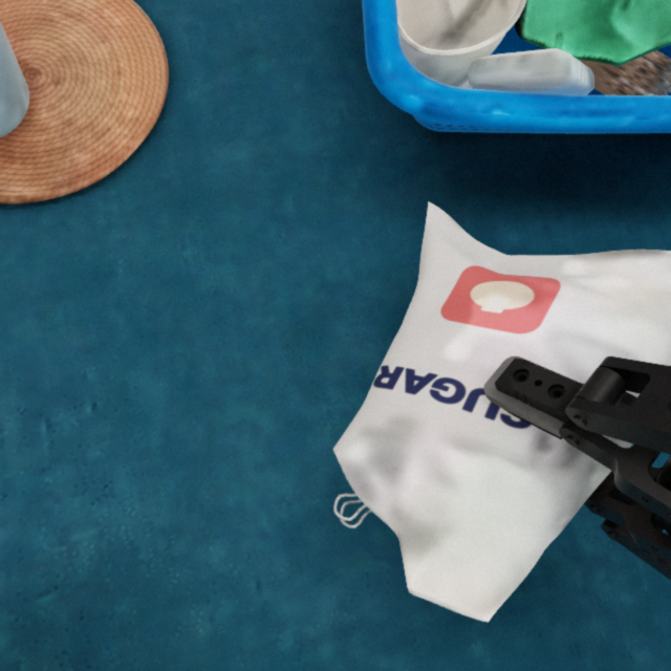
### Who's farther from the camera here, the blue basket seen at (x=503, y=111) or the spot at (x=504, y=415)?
The blue basket seen at (x=503, y=111).

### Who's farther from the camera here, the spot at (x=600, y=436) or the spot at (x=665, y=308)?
The spot at (x=665, y=308).

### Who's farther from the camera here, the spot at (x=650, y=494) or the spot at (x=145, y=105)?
The spot at (x=145, y=105).

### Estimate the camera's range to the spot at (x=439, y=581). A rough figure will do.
26 cm.

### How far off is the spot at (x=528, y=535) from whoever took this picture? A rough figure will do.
26 cm.

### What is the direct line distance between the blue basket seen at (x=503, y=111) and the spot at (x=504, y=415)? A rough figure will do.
16 cm.

